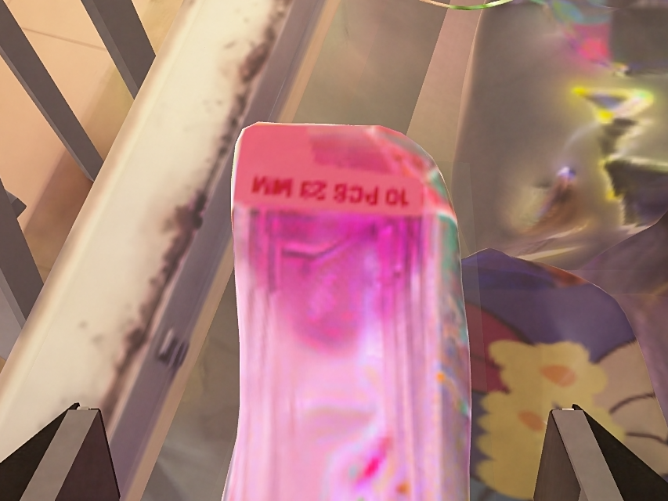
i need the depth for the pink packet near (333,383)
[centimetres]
approx. 16.3 cm
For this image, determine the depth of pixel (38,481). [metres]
approx. 0.118 m
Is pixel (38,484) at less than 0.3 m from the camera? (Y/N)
Y
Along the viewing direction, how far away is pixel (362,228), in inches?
approx. 7.0 in
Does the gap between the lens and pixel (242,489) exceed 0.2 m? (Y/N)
N
